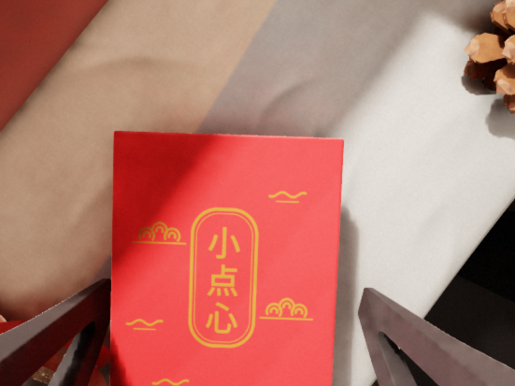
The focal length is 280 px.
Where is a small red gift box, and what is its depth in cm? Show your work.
Position in the image: (239, 312)
Edge pixels: (111, 302), (335, 310)
Size in the image = √((335 - 111)² + (310 - 302)²) = 224 px
Physical size ≈ 7.6 cm
Distance = focal length × physical size / size in the image = 280 × 7.6 / 224 = 9.5 cm
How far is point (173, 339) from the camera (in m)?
0.095
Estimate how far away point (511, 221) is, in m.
0.545
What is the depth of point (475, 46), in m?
0.118
